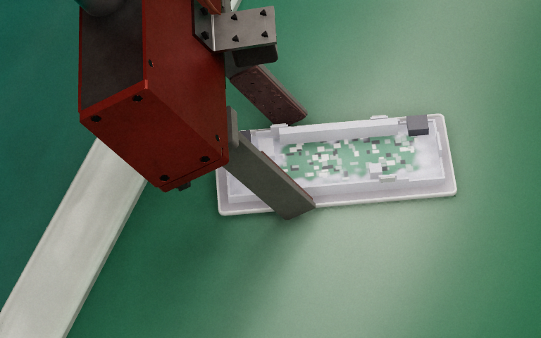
[request] How much farther away does point (x=36, y=147) sit than point (x=145, y=39)?
[reply] By about 18.1 centimetres.
[request] How far away does point (x=359, y=119) sit from the point where this was shot?
[reply] 114.6 centimetres, roughly.
[request] depth from camera for point (x=436, y=108)
[reply] Looks like 114.9 centimetres.
[request] Tell me the distance between point (x=468, y=301) and point (x=287, y=260).
[reply] approx 10.5 centimetres
